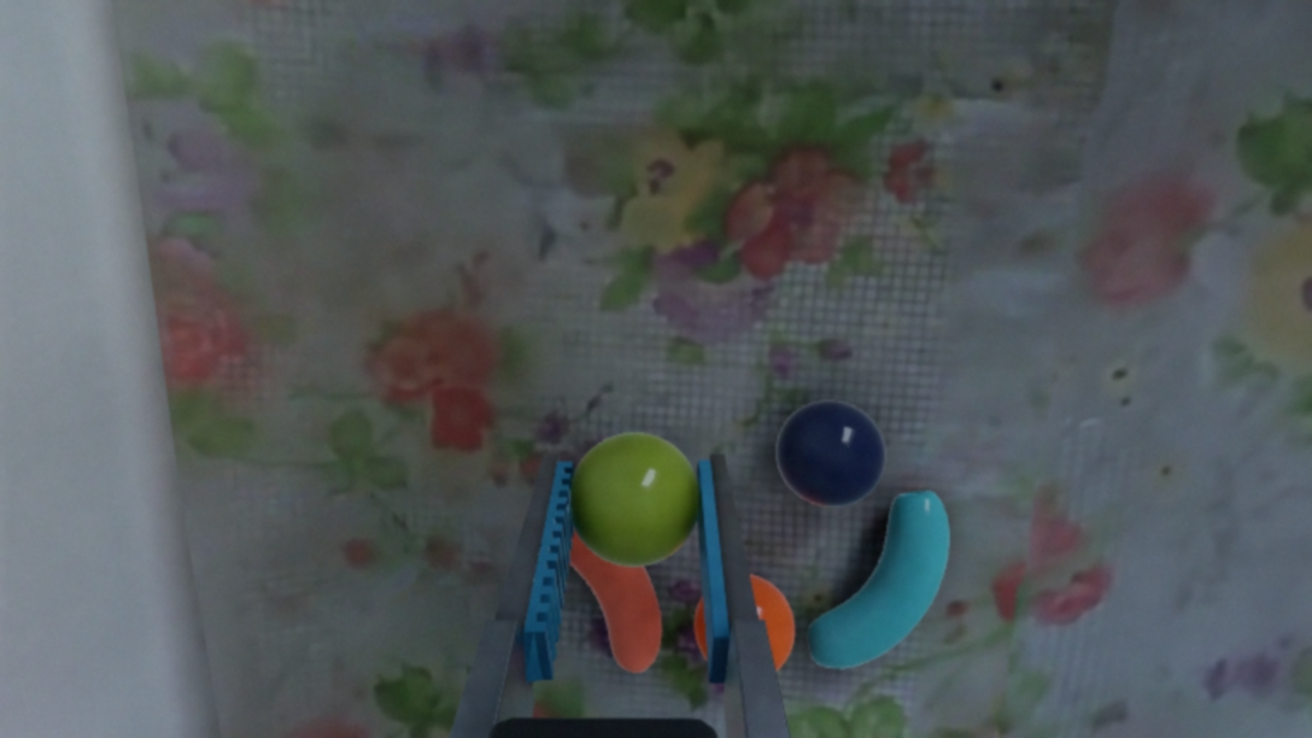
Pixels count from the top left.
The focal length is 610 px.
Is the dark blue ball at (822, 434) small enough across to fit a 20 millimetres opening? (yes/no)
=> no
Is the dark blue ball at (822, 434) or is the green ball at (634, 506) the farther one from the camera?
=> the dark blue ball
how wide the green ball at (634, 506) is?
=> 30 millimetres
